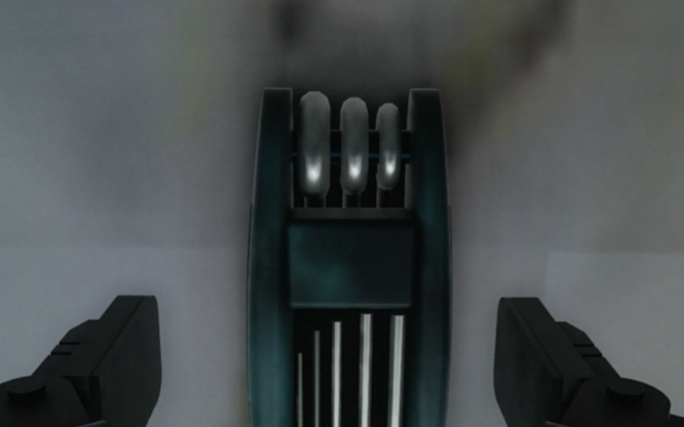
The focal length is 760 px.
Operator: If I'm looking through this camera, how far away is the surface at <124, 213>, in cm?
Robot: Estimated at 16.8 cm.
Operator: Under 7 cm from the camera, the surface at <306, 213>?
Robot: no
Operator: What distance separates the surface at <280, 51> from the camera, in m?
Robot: About 0.159 m from the camera.
